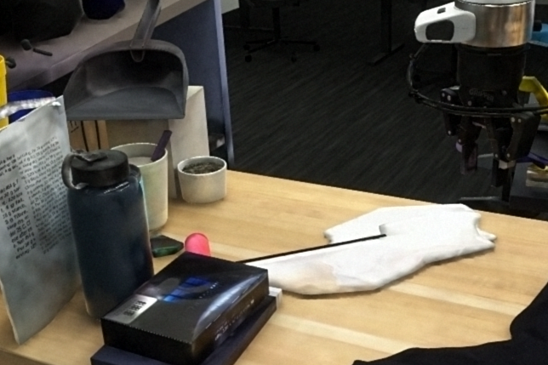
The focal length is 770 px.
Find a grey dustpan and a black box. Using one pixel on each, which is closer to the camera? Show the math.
Grey dustpan: pixel (157, 76), depth ≈ 142.5 cm
Black box: pixel (202, 320), depth ≈ 88.0 cm
Depths: 88.0 < 142.5
Answer: black box
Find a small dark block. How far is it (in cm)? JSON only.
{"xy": [168, 248], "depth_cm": 114.6}
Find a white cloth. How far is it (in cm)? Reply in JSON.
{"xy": [373, 242], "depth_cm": 114.3}
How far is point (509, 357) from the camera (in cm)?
88.5
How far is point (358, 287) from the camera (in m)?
1.030
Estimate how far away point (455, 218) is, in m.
1.202
